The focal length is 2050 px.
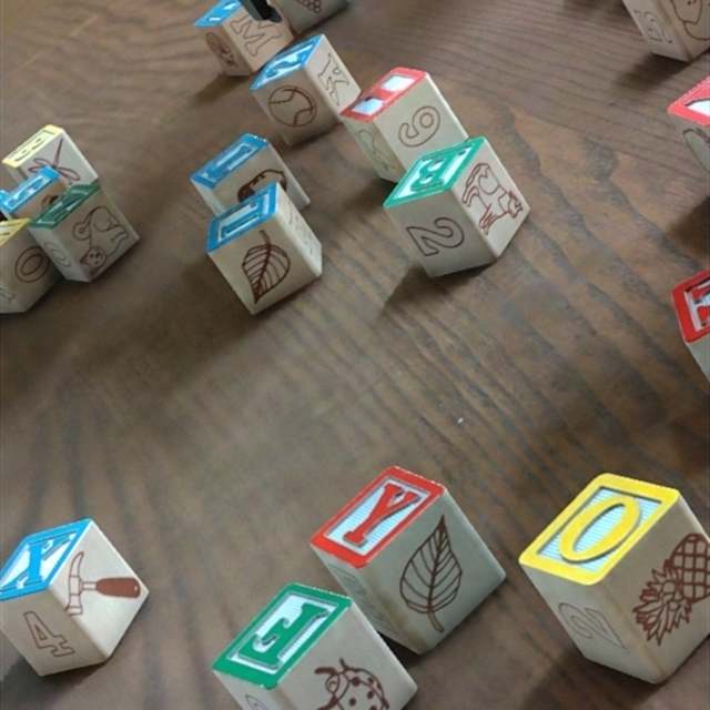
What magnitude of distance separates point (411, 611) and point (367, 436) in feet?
0.412

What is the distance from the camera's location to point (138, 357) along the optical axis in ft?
2.566

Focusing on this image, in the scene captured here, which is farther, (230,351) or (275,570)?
(230,351)

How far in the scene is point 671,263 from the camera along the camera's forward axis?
0.595 m

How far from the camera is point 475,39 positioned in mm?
858

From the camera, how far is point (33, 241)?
908 mm

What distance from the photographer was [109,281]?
0.876 m

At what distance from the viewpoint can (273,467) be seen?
25.07 inches

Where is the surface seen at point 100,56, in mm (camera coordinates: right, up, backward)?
(-153, 179, -1231)

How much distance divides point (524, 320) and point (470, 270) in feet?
0.184

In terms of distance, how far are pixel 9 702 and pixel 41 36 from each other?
0.839 metres

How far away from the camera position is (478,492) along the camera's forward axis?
55.2 cm

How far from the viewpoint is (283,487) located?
0.622m

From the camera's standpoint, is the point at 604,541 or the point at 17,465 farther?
the point at 17,465

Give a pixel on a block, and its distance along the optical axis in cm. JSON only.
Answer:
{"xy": [628, 585], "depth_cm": 43.2}

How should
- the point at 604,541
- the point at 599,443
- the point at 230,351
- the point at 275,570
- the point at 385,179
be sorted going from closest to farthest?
the point at 604,541, the point at 599,443, the point at 275,570, the point at 230,351, the point at 385,179

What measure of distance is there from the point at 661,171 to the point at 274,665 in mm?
246

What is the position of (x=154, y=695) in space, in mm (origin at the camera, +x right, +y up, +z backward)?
(-55, -93, -564)
